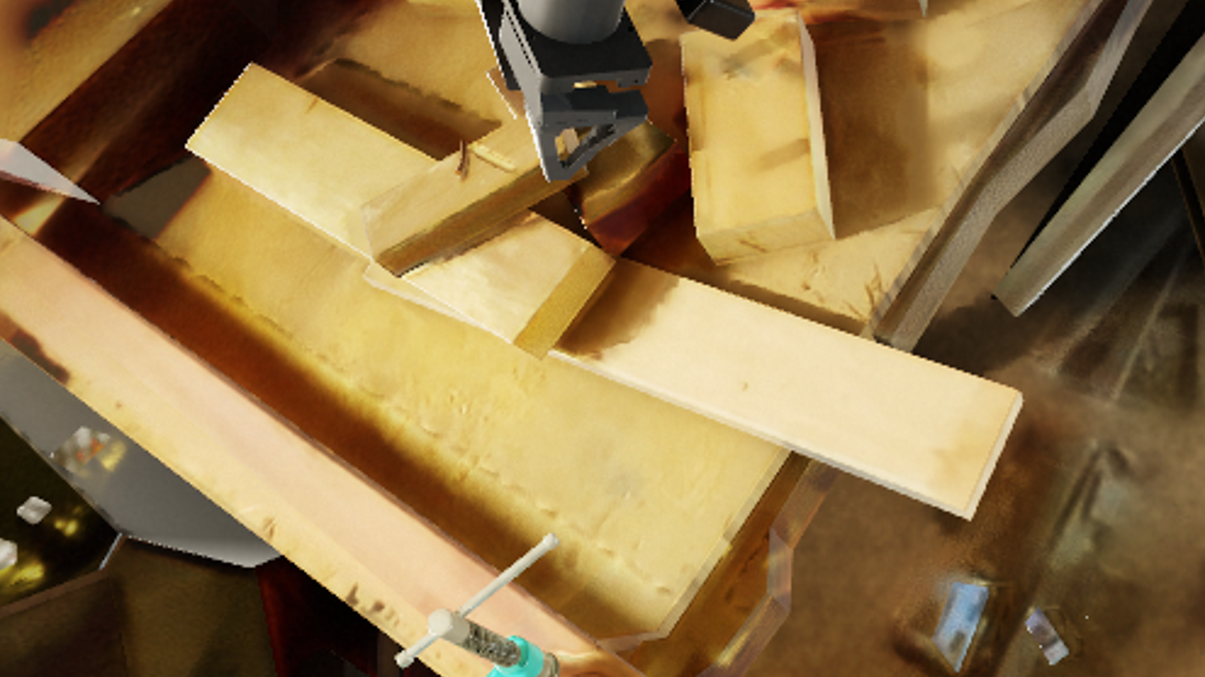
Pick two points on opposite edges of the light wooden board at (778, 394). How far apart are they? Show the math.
Real span: about 7.6 cm
Endpoints: (761, 437), (808, 319)
Apparent span = sqrt((808 - 761)^2 + (437 - 319)^2) = 127 px
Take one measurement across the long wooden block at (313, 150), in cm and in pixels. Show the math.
Real span: about 7.6 cm
Endpoints: (281, 204), (338, 109)
Apparent span = sqrt((338 - 281)^2 + (204 - 109)^2) = 111 px
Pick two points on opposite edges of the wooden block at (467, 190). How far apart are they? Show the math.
Real span: about 5.1 cm
Endpoints: (448, 155), (487, 228)
Apparent span = sqrt((487 - 448)^2 + (228 - 155)^2) = 83 px
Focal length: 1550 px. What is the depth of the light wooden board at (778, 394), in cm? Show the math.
Depth = focal length * real span / apparent span = 1550 * 7.6 / 127 = 92.8 cm
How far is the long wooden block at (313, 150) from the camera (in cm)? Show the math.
Depth = focal length * real span / apparent span = 1550 * 7.6 / 111 = 106.1 cm
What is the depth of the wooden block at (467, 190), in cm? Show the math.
Depth = focal length * real span / apparent span = 1550 * 5.1 / 83 = 95.2 cm
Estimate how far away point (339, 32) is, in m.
1.156
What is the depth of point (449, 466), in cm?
96.8
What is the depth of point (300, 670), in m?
1.774
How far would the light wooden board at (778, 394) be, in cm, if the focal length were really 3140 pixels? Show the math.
Depth = focal length * real span / apparent span = 3140 * 7.6 / 127 = 187.9 cm
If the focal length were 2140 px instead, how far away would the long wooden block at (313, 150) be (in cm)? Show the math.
Depth = focal length * real span / apparent span = 2140 * 7.6 / 111 = 146.5 cm
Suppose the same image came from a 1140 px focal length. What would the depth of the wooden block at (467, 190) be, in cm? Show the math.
Depth = focal length * real span / apparent span = 1140 * 5.1 / 83 = 70.0 cm
